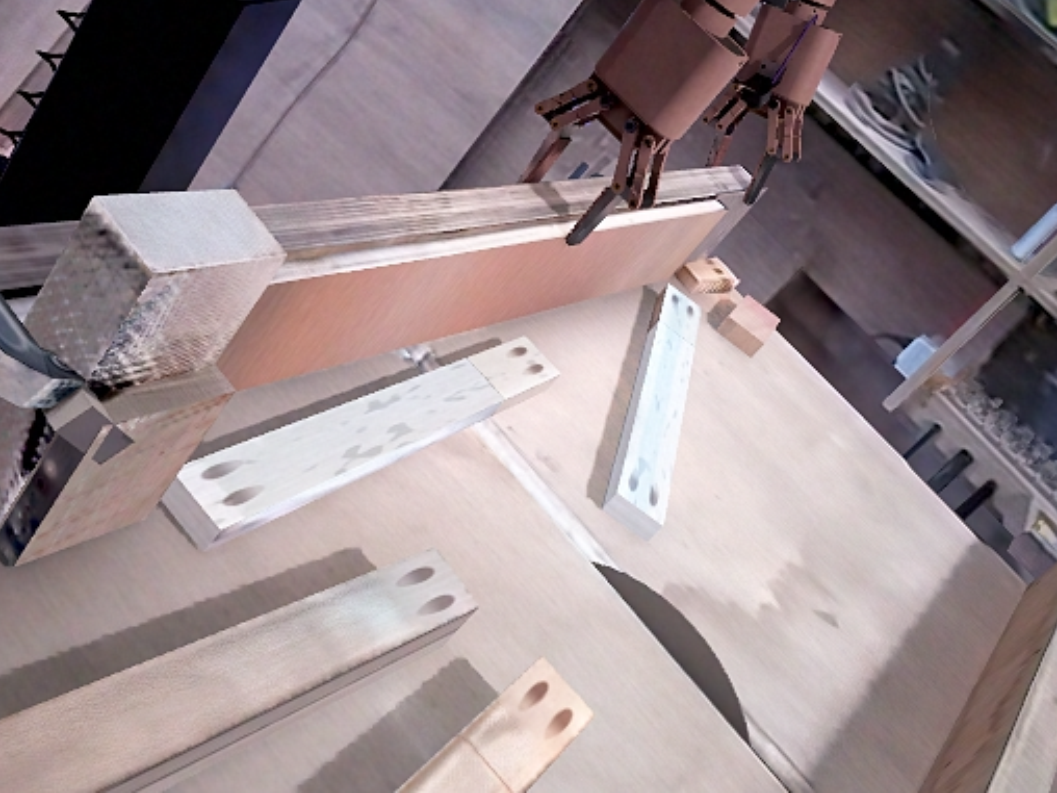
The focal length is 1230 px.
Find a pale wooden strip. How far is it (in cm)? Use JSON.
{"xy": [221, 510], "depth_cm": 64.9}
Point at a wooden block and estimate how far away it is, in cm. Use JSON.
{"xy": [171, 323], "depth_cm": 53.8}
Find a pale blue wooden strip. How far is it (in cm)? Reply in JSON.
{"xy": [666, 369], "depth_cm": 109.2}
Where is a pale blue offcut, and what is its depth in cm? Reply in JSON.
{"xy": [687, 313], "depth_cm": 121.3}
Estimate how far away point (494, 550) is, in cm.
79.5
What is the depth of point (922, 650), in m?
1.04
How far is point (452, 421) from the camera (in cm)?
83.6
